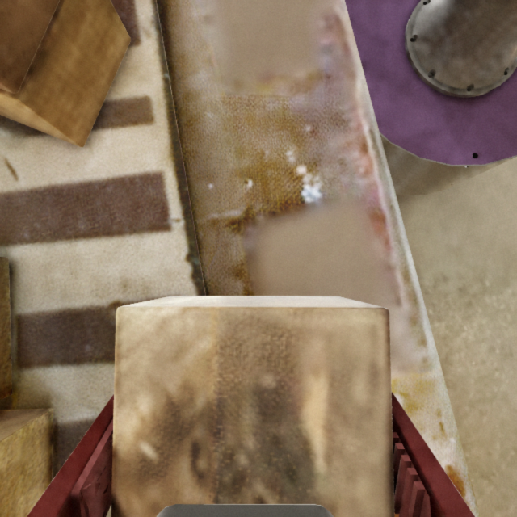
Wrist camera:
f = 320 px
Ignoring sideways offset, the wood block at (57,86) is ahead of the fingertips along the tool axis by ten centimetres.
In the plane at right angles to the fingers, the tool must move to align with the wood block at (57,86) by eleven centimetres to the left and thirteen centimetres up.
